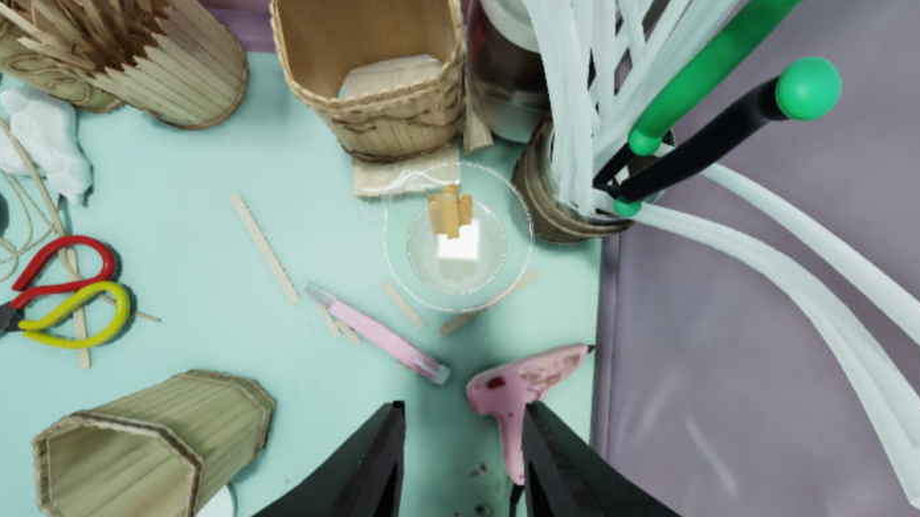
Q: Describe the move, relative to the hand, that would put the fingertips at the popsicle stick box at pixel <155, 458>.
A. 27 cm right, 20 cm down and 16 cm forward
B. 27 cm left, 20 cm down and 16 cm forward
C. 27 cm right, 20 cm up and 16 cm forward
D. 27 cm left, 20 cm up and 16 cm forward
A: B
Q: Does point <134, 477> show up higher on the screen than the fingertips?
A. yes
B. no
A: B
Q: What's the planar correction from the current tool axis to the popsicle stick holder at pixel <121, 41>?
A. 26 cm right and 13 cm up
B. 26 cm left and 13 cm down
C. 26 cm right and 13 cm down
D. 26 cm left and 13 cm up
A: D
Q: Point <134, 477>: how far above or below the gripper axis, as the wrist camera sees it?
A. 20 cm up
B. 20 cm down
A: B
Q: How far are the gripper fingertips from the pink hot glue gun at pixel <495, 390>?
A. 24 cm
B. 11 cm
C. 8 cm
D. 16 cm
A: A
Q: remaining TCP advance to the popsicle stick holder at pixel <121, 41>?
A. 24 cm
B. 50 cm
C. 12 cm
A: A
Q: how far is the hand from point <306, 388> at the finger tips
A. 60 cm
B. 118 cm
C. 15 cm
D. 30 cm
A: D
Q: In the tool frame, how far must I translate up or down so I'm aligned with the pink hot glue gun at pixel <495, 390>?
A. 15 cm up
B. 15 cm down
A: B
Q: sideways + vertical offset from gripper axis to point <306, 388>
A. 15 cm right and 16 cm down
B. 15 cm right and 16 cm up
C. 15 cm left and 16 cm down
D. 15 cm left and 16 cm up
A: C
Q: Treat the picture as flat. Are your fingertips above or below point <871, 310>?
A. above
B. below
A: B
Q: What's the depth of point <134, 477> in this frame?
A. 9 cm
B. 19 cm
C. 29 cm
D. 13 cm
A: C
